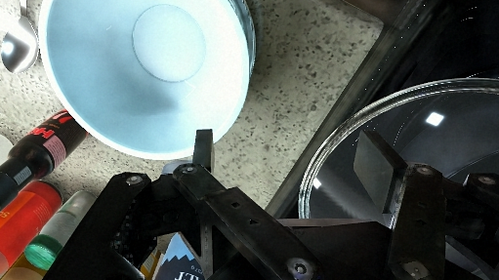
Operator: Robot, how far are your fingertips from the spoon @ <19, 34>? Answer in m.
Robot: about 0.367 metres
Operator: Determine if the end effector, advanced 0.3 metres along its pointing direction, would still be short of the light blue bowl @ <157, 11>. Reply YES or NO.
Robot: NO
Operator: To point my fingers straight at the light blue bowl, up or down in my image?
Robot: up
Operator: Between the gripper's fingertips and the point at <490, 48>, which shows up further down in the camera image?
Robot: the gripper's fingertips
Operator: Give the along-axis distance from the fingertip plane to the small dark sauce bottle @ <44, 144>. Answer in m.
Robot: about 0.179 metres
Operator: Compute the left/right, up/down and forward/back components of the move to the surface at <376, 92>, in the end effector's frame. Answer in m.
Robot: 0.108 metres right, 0.023 metres down, 0.147 metres forward
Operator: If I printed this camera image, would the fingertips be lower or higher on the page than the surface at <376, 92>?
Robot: lower
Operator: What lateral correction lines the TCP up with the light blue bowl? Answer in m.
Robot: 0.093 metres left
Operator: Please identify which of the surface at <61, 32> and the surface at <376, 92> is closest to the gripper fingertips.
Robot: the surface at <376, 92>
